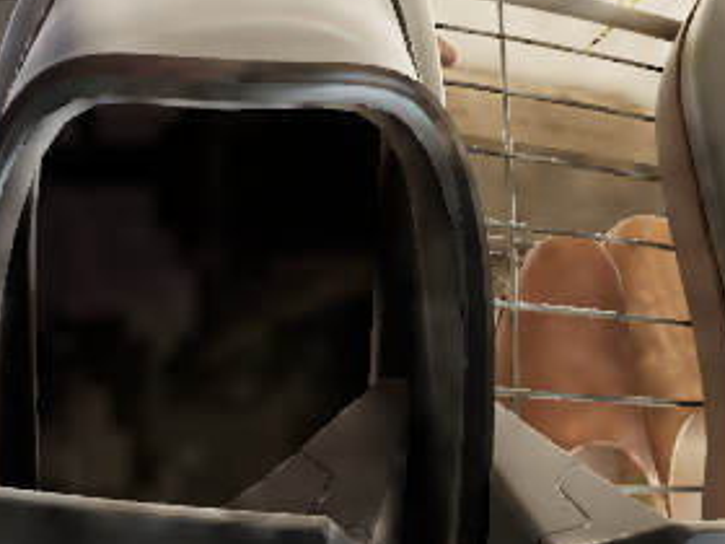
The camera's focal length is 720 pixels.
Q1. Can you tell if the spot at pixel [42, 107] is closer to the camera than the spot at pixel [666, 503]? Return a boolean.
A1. true

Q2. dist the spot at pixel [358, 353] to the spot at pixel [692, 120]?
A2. approximately 153 millimetres

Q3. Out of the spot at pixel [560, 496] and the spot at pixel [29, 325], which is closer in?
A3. the spot at pixel [560, 496]

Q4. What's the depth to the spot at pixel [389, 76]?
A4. approximately 77 millimetres

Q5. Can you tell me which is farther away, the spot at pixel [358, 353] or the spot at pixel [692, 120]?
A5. the spot at pixel [692, 120]

